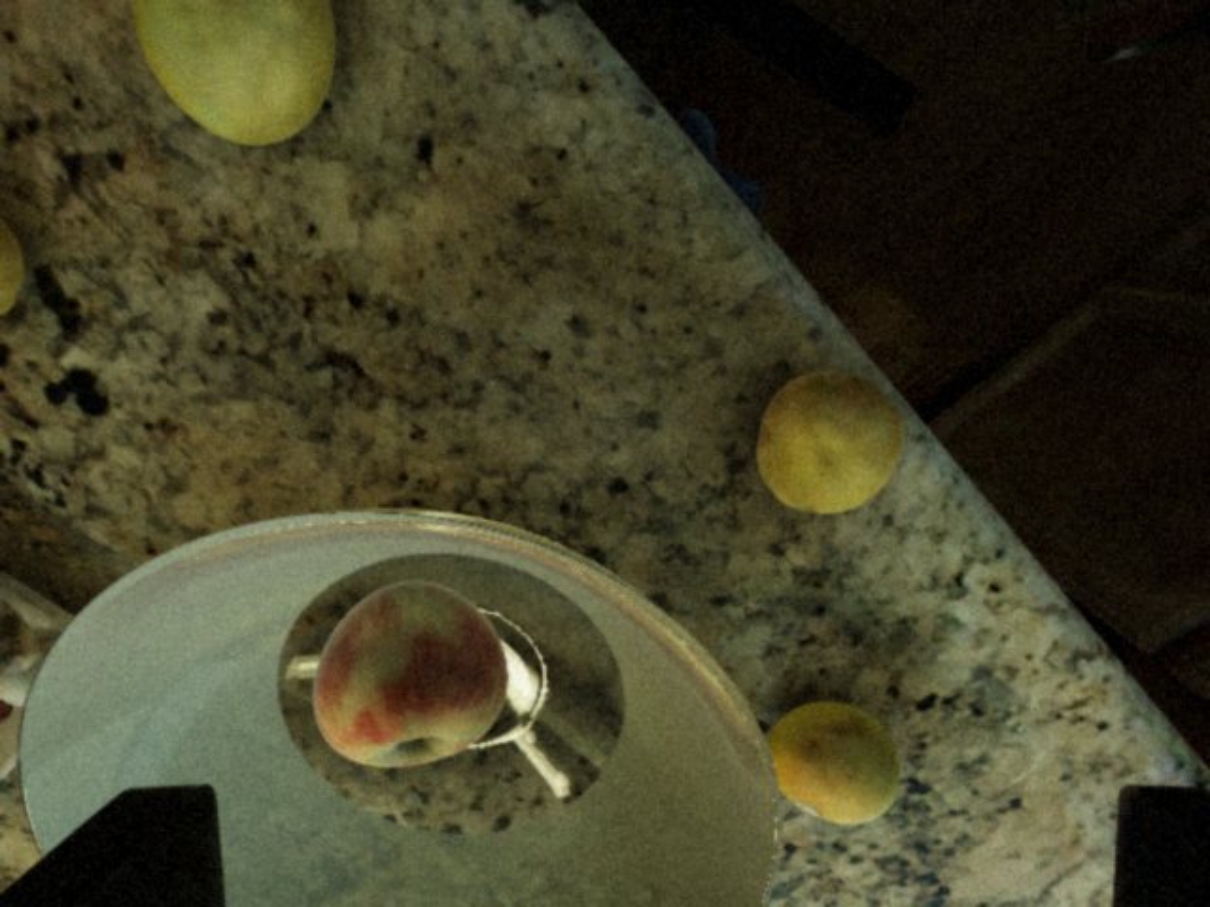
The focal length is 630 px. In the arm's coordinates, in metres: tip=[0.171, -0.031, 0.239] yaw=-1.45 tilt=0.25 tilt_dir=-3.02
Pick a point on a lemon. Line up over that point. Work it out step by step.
Lemon: pixel (817, 766)
Spot straight below the gripper: (617, 375)
Error right in the image ≈ 0.096 m
Error up in the image ≈ -0.182 m
Image right, in the arm's axes = (cos(yaw), sin(yaw)) = (cos(-1.45), sin(-1.45)) = (0.121, -0.993)
Image up, in the arm's axes = (-sin(yaw), cos(yaw)) = (0.993, 0.121)
Move = error right * image right + error up * image up = 0.096 * (0.121, -0.993) + (-0.182) * (0.993, 0.121) = (-0.169, -0.117) m
Goal = tip + move = (0.171, -0.031) + (-0.169, -0.117) = (0.002, -0.148) m
Length of the move = sqrt((-0.169)^2 + (-0.117)^2) = 0.206 m
Lined up before the move (within 0.02 m)? 0.206 >= 0.02, so no
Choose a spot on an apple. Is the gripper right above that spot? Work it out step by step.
Apple: pixel (435, 662)
Spot straight below the gripper: (617, 375)
Error right in the image ≈ -0.075 m
Error up in the image ≈ -0.102 m
Image right, in the arm's axes = (cos(yaw), sin(yaw)) = (cos(-1.45), sin(-1.45)) = (0.121, -0.993)
Image up, in the arm's axes = (-sin(yaw), cos(yaw)) = (0.993, 0.121)
Move = error right * image right + error up * image up = -0.075 * (0.121, -0.993) + (-0.102) * (0.993, 0.121) = (-0.110, 0.062) m
Goal = tip + move = (0.171, -0.031) + (-0.110, 0.062) = (0.061, 0.031) m
Length of the move = sqrt((-0.110)^2 + 0.062^2) = 0.126 m
Lined up (within 0.02 m)? 0.126 >= 0.02, so no
